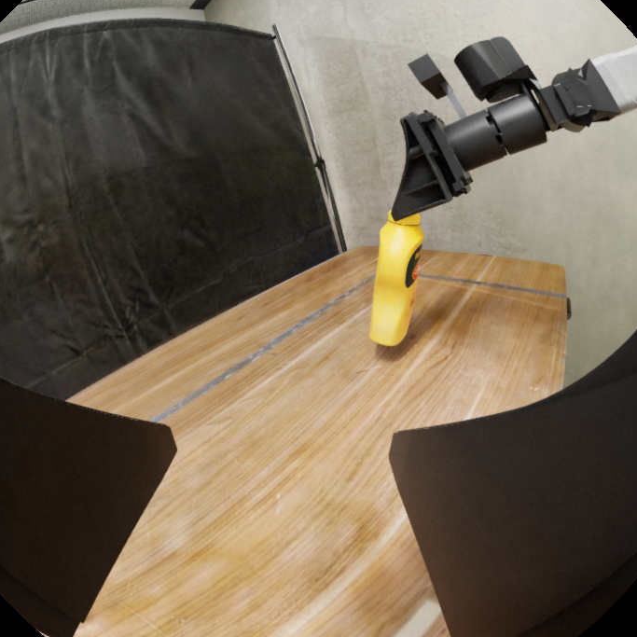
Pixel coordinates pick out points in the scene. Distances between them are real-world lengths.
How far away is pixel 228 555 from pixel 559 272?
33.43 inches

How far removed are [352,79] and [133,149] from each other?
730mm

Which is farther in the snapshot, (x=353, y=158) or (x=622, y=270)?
(x=353, y=158)

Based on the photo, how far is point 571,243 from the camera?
554mm

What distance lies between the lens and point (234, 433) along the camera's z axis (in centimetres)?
35.0

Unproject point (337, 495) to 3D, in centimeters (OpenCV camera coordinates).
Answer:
(1.9, 17.4, 25.0)

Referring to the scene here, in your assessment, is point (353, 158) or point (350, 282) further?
point (353, 158)

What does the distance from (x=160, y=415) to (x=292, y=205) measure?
2.375ft

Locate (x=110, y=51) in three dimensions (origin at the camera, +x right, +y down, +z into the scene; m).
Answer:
(-0.492, -0.630, 0.348)

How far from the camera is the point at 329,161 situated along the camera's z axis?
0.995 metres

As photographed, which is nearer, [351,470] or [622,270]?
[351,470]

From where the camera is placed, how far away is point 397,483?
0.077 m

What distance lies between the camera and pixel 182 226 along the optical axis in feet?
2.040

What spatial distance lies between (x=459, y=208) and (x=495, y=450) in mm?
890

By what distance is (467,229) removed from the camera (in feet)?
2.524

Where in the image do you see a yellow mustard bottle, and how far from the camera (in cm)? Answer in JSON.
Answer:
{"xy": [399, 294], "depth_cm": 35.2}

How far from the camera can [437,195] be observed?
10.91 inches

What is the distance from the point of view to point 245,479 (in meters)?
0.282
